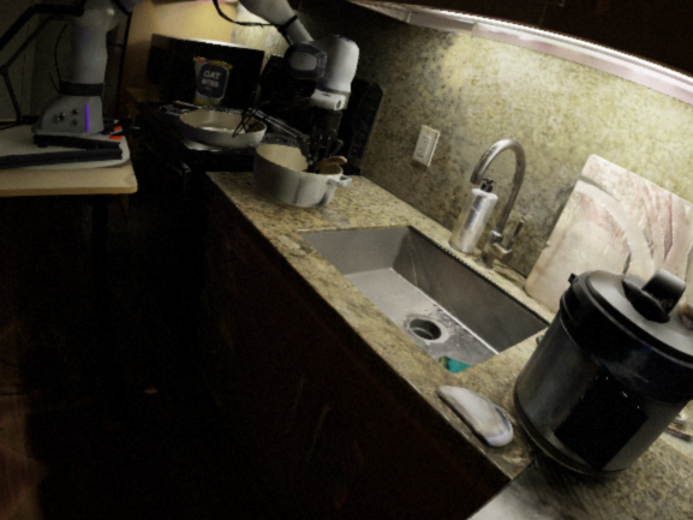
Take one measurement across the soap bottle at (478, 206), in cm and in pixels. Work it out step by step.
True size ≈ 21.4 cm
Endpoints: (458, 251), (491, 179)
Size in the image = √((491 - 458)² + (251 - 179)²) = 79 px
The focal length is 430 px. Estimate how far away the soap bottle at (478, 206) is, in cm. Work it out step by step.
Distance from the camera = focal length × true size / size in the image = 430 × 21.4 / 79 = 116.5 cm
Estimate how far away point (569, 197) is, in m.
0.935
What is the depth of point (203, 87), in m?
1.806
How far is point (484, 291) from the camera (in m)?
1.042
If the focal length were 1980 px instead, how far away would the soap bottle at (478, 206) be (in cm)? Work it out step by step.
Distance from the camera = focal length × true size / size in the image = 1980 × 21.4 / 79 = 536.4 cm
